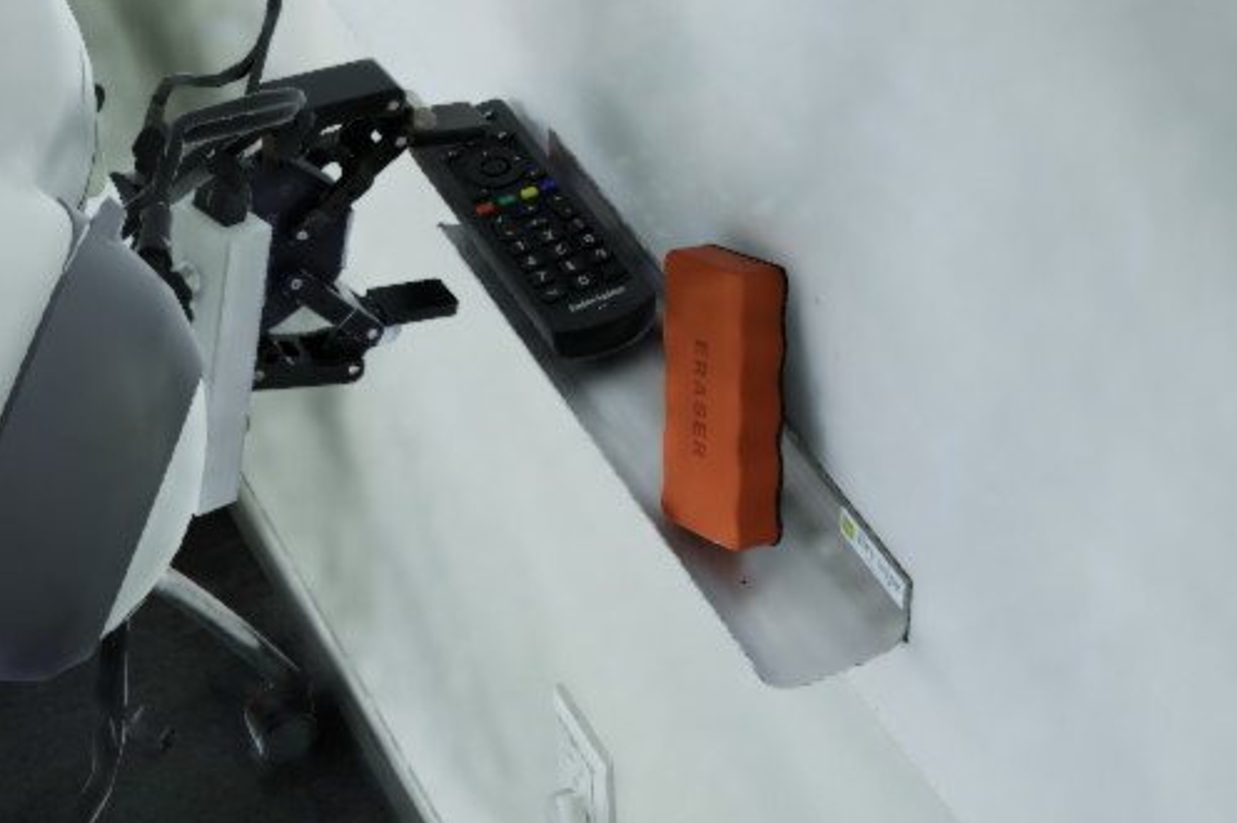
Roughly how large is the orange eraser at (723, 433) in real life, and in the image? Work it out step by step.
Real size ≈ 11.4 cm
Endpoints: (722, 546), (726, 249)
Size in the image = √((726 - 722)² + (546 - 249)²) = 297 px
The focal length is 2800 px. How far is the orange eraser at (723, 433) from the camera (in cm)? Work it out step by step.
Depth = focal length × real size / size in the image = 2800 × 11.4 / 297 = 107.5 cm
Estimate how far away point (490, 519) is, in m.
1.673
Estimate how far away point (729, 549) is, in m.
1.103
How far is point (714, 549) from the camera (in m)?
1.104
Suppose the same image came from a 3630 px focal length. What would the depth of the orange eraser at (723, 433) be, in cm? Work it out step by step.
Depth = focal length × real size / size in the image = 3630 × 11.4 / 297 = 139.3 cm
